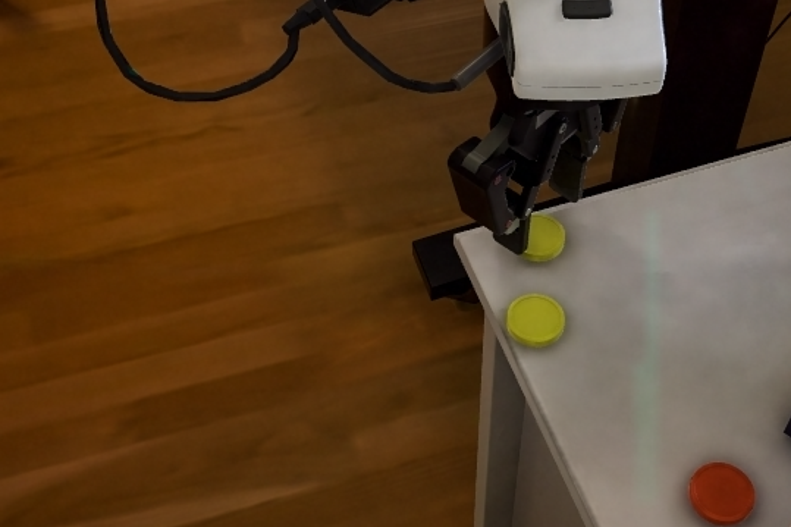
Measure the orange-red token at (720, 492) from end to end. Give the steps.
Physical size: about 3.3 cm
Endpoints: (697, 469), (745, 517)
Size in pixels = sqrt((745 - 697)^2 + (517 - 469)^2) = 68 px
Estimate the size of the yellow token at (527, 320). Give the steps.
Physical size: about 3.3 cm
Endpoints: (506, 320), (565, 320)
Size in pixels = 565 - 506 = 59 px
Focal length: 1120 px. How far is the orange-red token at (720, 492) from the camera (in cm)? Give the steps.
Depth = focal length * physical size / size in pixels = 1120 * 3.3 / 68 = 54.4 cm
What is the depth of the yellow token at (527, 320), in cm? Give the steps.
Depth = focal length * physical size / size in pixels = 1120 * 3.3 / 59 = 62.6 cm
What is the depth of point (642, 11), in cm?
47.1
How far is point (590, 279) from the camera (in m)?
0.656
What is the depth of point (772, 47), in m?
1.730
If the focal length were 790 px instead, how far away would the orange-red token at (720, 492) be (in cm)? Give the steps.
Depth = focal length * physical size / size in pixels = 790 * 3.3 / 68 = 38.3 cm
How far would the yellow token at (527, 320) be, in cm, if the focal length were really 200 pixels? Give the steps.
Depth = focal length * physical size / size in pixels = 200 * 3.3 / 59 = 11.2 cm
